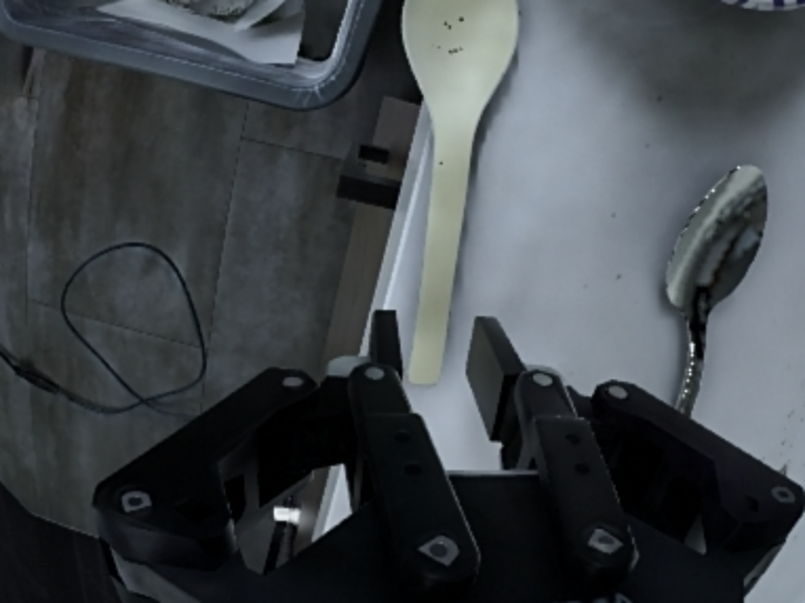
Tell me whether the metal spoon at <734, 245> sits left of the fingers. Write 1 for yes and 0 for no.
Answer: 0
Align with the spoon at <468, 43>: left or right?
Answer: Right
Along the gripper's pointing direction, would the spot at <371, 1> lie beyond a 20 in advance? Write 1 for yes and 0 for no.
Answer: 0
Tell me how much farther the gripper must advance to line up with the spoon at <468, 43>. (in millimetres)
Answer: Roughly 25 mm
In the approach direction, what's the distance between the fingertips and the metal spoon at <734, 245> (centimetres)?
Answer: Roughly 1.7 cm
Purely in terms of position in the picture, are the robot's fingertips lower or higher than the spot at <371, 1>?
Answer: Lower
